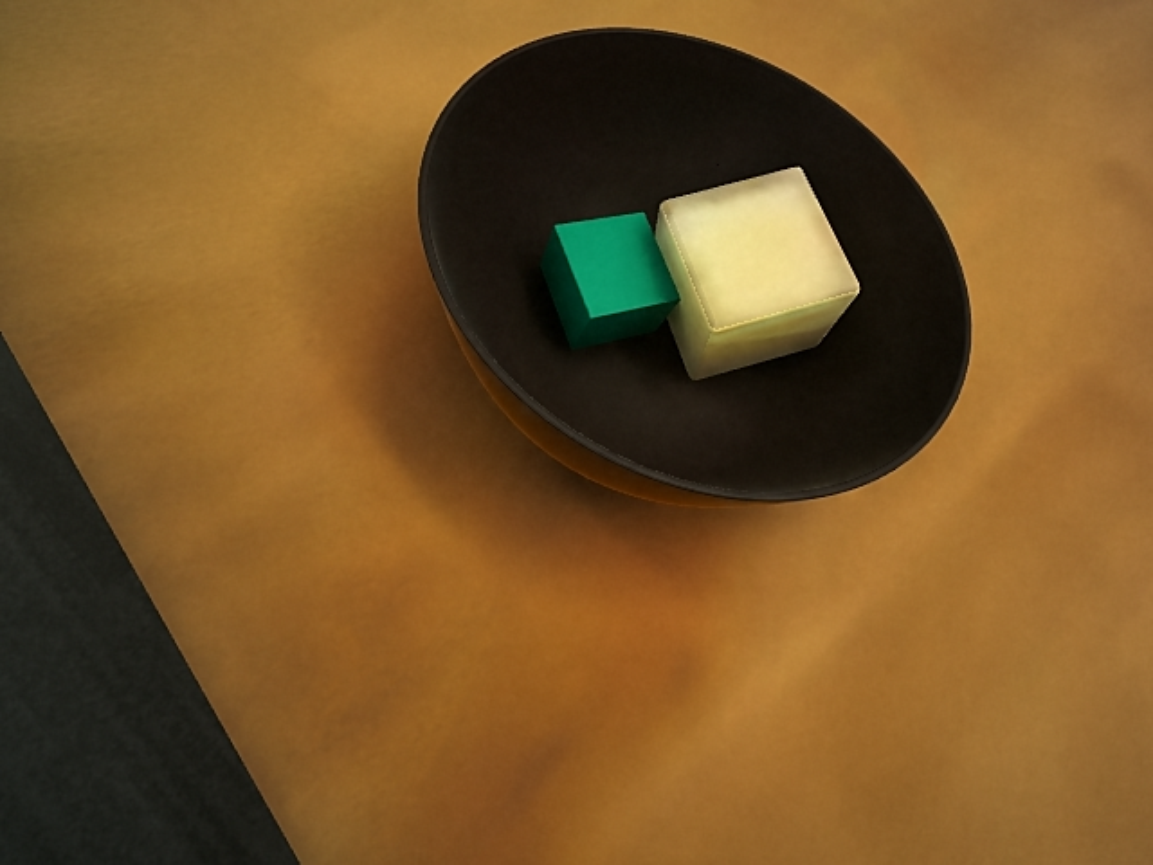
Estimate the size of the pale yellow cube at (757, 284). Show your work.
Physical size ≈ 6.4 cm
Edge pixels: (729, 184), (778, 356)
Apparent size = √((778 - 729)² + (356 - 184)²) = 179 px
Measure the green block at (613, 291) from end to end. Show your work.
Physical size ≈ 4.4 cm
Edge pixels: (587, 220), (630, 336)
Apparent size = √((630 - 587)² + (336 - 220)²) = 124 px
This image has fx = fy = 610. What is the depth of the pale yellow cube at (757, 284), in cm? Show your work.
Distance = focal length × physical size / apparent size = 610 × 6.4 / 179 = 21.8 cm
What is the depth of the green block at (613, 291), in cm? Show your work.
Distance = focal length × physical size / apparent size = 610 × 4.4 / 124 = 21.6 cm
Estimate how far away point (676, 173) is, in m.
0.25
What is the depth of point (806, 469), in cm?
19.5
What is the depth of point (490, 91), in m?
0.19
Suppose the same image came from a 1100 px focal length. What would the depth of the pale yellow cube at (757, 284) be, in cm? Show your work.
Distance = focal length × physical size / apparent size = 1100 × 6.4 / 179 = 39.3 cm
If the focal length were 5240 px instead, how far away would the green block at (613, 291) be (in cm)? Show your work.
Distance = focal length × physical size / apparent size = 5240 × 4.4 / 124 = 185.9 cm
